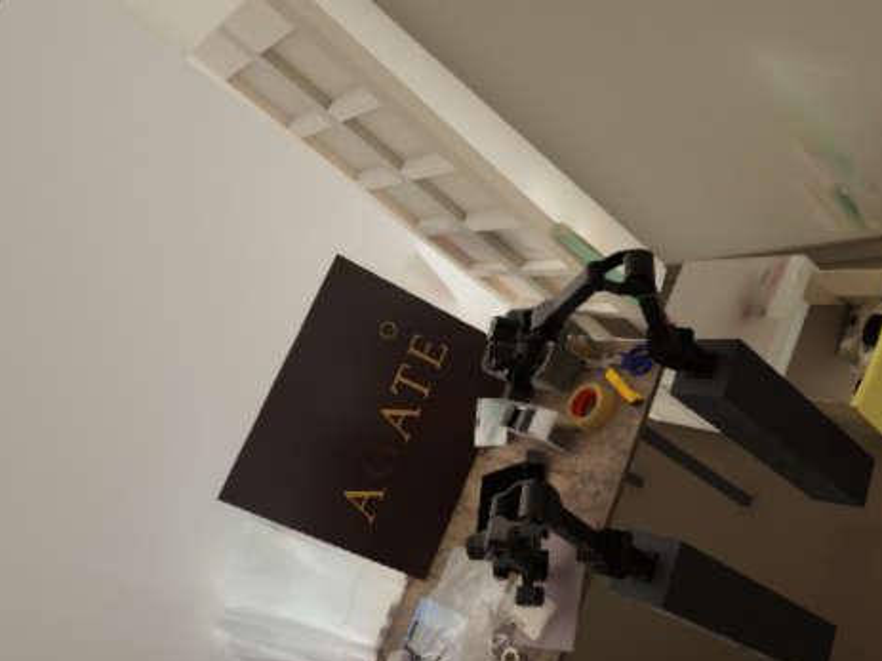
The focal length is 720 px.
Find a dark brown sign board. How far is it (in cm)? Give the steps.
Position in the image: (355, 435)
Endpoints: (320, 540), (434, 306)
Size in pixels = sqrt((434 - 320)**2 + (540 - 306)**2) = 260 px
Real size ~ 70.6 cm
Depth = focal length * real size / size in pixels = 720 * 70.6 / 260 = 195.5 cm
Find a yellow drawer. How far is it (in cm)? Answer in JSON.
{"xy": [839, 336], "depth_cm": 206.7}
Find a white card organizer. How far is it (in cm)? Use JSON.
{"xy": [561, 433], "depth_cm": 177.4}
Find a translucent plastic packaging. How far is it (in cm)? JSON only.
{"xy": [442, 620], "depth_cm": 180.5}
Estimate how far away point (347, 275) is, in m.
1.958
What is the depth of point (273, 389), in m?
1.865
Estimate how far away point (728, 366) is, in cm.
156.5
